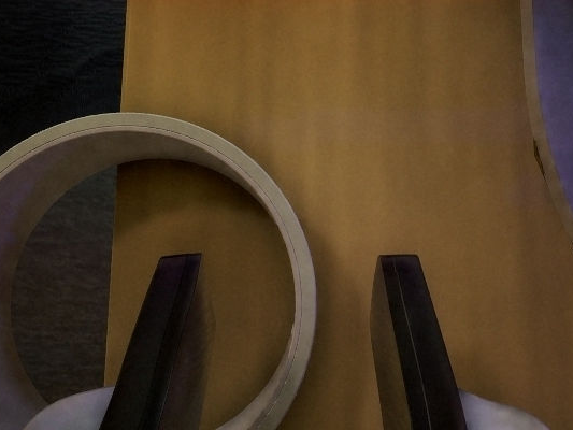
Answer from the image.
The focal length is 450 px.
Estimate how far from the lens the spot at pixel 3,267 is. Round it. 5 inches.
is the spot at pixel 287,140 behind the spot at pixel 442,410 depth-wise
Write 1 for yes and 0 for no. 1
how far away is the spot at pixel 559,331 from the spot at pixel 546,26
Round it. 3 inches.
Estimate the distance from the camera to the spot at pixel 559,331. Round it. 5 inches.
